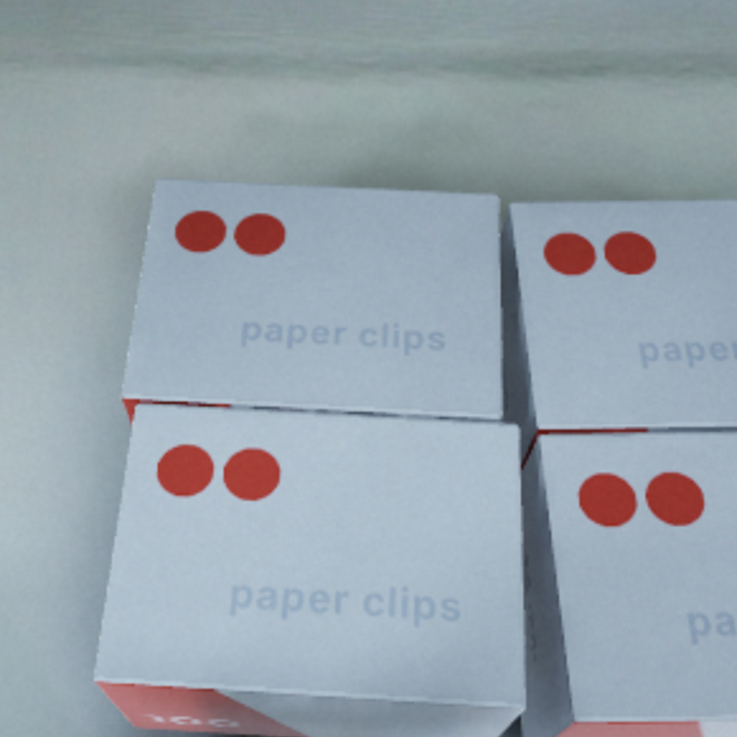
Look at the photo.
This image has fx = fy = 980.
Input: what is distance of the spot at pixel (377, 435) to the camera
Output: 12.8 cm or so.
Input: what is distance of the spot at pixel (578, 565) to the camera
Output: 12.0 cm or so.
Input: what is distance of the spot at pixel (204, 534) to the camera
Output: 11.9 cm or so.
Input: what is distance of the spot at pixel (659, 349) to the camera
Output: 13.7 cm or so.
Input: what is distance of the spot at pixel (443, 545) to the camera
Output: 12.0 cm or so.
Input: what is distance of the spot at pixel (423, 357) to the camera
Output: 13.4 cm or so.
